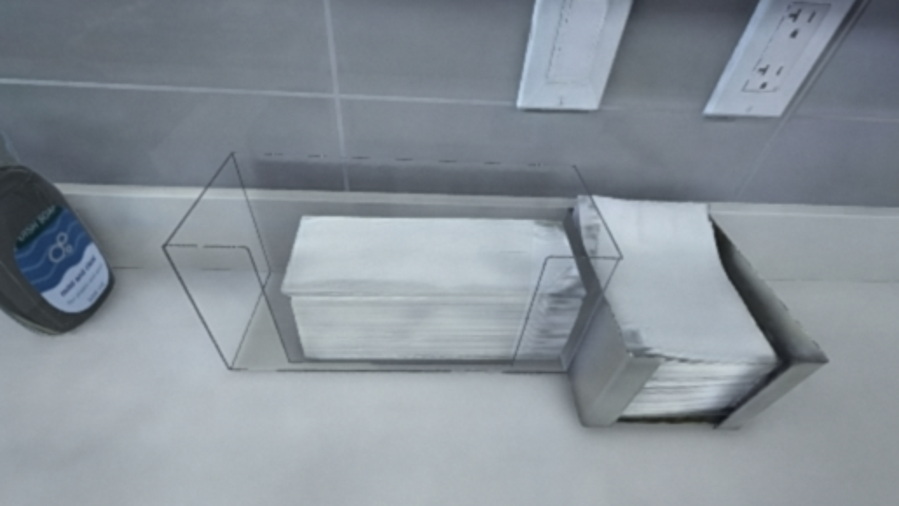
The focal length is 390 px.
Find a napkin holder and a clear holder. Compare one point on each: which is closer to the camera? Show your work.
Napkin holder: at (592, 379), depth ≈ 31.0 cm
Clear holder: at (222, 278), depth ≈ 27.3 cm
Comparison: 27.3 < 31.0
Closer to the camera: clear holder
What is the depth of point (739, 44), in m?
0.31
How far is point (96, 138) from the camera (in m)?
0.34
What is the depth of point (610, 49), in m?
0.30
